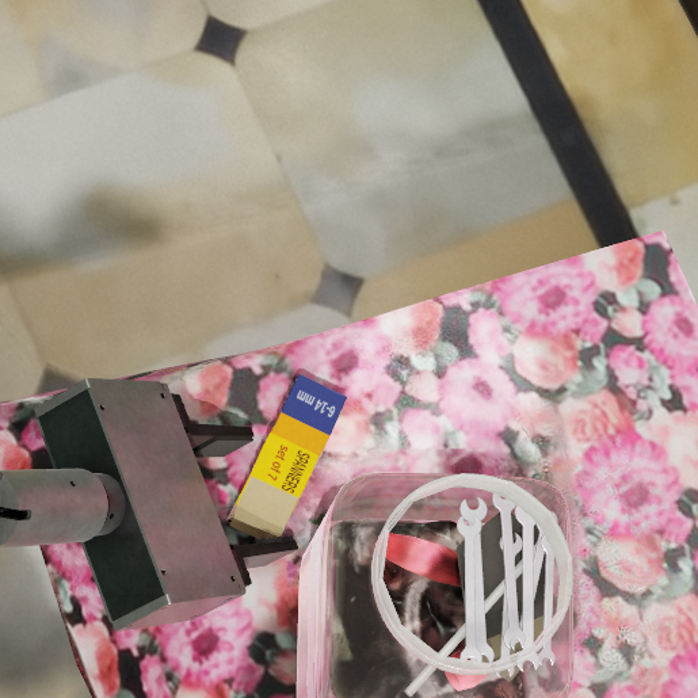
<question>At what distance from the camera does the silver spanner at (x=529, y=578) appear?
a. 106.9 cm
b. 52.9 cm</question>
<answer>a</answer>
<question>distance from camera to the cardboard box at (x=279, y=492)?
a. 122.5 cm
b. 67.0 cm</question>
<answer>a</answer>
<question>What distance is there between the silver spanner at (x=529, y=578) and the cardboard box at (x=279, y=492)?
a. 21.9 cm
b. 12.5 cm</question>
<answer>a</answer>
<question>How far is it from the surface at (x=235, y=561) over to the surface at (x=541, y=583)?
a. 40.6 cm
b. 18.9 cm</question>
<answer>b</answer>
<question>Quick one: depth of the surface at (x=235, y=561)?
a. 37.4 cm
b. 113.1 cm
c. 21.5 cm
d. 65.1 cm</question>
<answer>b</answer>
